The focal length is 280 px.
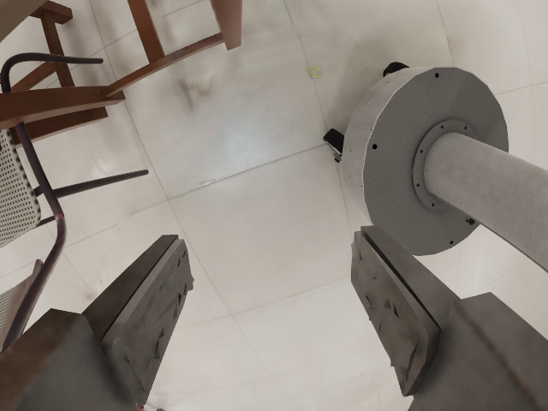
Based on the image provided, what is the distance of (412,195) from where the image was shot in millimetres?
652

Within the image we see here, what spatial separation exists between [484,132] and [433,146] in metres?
0.212

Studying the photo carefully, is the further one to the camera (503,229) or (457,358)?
(503,229)

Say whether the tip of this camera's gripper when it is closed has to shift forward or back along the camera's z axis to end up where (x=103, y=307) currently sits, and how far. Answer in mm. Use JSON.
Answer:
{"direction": "back", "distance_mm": 32}

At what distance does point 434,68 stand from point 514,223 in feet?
1.305

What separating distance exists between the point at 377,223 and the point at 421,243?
0.184 meters

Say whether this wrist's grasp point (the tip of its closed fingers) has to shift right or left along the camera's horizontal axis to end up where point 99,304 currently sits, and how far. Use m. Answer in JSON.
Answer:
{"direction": "left", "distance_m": 0.028}

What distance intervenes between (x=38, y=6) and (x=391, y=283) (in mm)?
264

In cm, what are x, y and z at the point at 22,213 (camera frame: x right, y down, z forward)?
(-49.5, 1.6, 38.7)

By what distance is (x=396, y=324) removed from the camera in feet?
0.130

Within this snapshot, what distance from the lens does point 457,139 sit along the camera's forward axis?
0.538m

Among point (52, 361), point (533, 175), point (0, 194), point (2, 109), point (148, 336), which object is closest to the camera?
point (52, 361)

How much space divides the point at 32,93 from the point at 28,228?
264 millimetres

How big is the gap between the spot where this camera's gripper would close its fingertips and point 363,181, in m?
0.594

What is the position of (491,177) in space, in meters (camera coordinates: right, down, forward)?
(0.412, -0.053, 0.411)

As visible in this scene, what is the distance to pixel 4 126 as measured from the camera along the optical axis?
29.9 centimetres

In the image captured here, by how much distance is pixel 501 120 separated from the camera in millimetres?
593

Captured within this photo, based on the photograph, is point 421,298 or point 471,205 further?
point 471,205

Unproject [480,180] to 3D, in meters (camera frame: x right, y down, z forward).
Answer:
(0.403, -0.049, 0.435)

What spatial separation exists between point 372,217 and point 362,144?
18.7 cm

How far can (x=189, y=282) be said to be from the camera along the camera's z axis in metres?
0.067

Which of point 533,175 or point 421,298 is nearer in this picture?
point 421,298

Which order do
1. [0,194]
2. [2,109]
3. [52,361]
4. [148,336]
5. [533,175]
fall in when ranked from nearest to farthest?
[52,361] < [148,336] < [2,109] < [533,175] < [0,194]

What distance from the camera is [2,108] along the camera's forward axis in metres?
0.272

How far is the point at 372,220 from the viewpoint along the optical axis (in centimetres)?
66.6

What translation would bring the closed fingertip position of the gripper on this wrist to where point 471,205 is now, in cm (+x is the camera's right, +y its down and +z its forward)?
(40.5, -1.5, 40.0)

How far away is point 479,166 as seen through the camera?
446 millimetres
